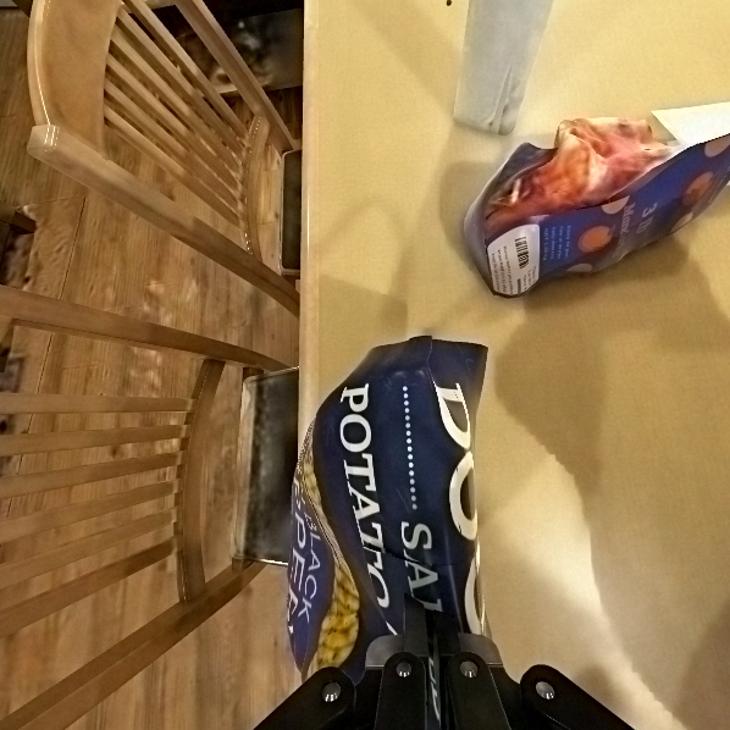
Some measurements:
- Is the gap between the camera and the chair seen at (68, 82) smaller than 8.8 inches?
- nope
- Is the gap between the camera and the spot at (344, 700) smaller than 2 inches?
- nope
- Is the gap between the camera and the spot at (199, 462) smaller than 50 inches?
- yep
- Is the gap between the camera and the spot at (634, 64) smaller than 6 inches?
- nope
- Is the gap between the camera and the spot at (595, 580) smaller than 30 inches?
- yep
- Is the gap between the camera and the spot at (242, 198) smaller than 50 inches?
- yep
